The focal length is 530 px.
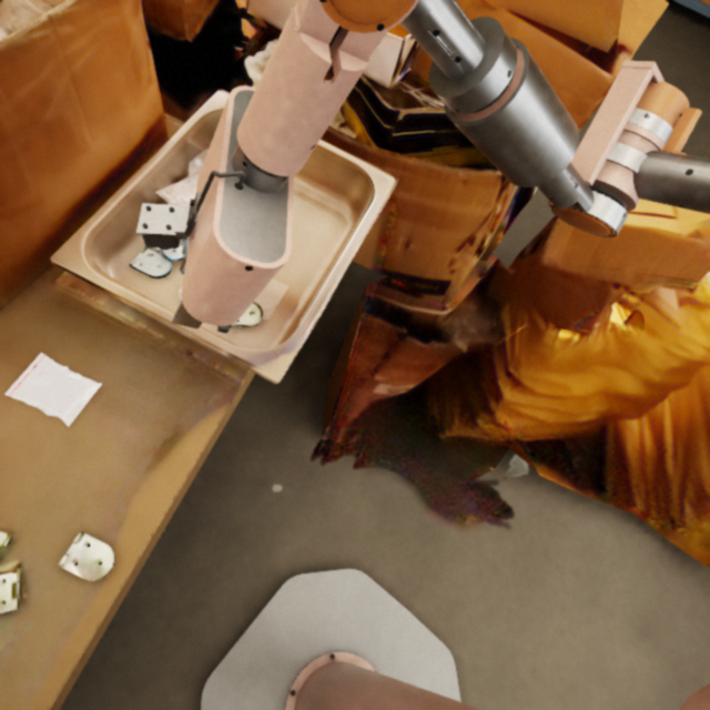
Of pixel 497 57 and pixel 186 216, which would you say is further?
pixel 186 216

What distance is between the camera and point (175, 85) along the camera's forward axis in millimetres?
710

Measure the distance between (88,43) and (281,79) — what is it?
31.8 centimetres

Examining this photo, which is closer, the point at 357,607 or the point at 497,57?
the point at 497,57

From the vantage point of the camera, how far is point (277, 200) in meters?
0.334

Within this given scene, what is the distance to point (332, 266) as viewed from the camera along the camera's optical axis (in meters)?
0.599

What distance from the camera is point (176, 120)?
2.399ft

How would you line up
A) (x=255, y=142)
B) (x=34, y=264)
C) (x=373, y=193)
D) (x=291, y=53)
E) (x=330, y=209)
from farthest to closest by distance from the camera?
(x=330, y=209)
(x=373, y=193)
(x=34, y=264)
(x=255, y=142)
(x=291, y=53)

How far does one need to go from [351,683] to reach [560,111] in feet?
2.606

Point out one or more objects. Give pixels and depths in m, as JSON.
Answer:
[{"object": "silver hinge", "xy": [156, 260], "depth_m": 0.622}, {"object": "white zip bag", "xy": [64, 402], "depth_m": 0.532}]

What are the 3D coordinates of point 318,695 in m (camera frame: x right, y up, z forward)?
(-0.059, -0.560, 0.870)

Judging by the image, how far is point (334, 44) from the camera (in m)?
0.263

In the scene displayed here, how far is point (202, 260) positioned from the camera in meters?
0.319

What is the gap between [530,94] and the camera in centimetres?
32.6

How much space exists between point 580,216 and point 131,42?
473 mm

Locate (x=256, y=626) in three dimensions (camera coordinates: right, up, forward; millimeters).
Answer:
(-202, -558, 1085)

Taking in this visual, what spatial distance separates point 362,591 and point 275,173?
1053 millimetres

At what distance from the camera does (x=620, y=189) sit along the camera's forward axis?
0.448 m
